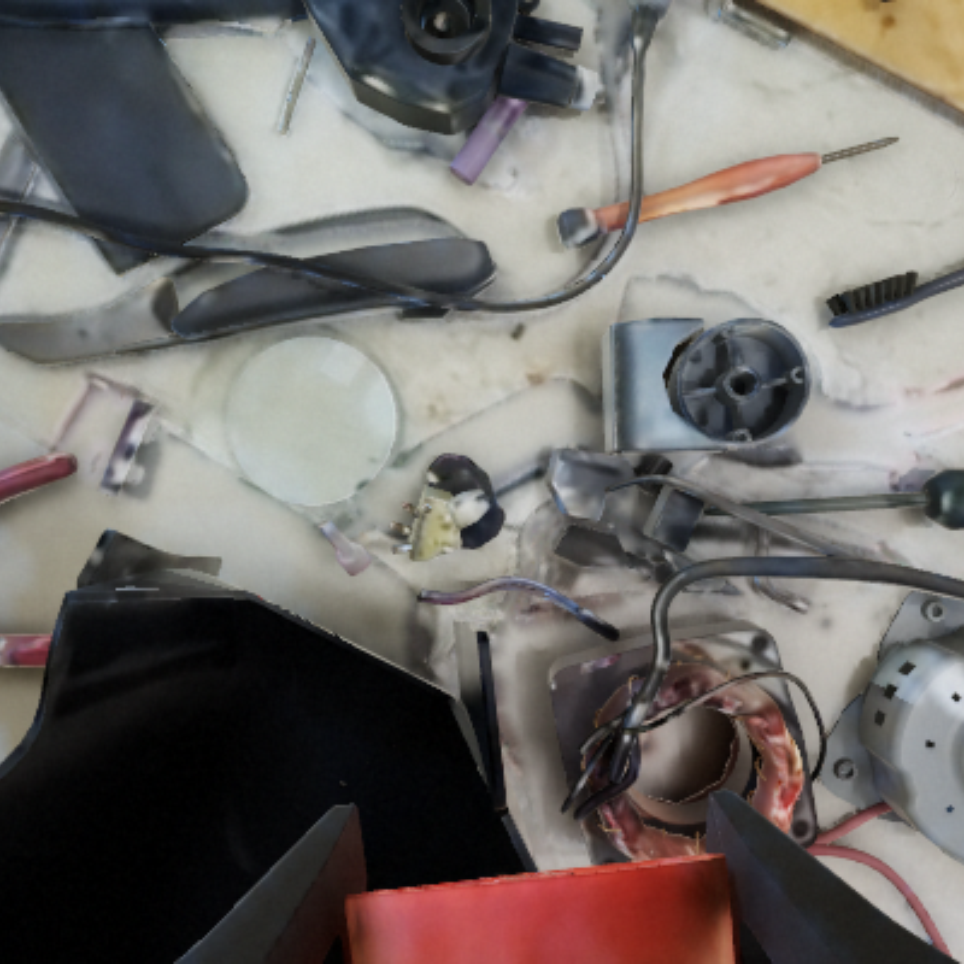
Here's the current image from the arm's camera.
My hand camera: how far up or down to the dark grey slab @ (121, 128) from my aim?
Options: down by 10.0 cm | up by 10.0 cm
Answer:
up by 10.0 cm
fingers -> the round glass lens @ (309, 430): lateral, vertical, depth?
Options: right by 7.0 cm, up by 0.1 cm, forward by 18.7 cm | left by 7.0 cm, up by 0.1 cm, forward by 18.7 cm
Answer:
left by 7.0 cm, up by 0.1 cm, forward by 18.7 cm
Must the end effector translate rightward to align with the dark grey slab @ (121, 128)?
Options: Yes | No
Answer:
No
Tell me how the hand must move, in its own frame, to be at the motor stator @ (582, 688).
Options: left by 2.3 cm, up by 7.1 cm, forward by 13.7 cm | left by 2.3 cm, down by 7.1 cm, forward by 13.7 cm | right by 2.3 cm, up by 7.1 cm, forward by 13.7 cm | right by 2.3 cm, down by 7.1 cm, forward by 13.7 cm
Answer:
right by 2.3 cm, down by 7.1 cm, forward by 13.7 cm
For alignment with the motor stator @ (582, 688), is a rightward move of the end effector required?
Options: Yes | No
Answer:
Yes
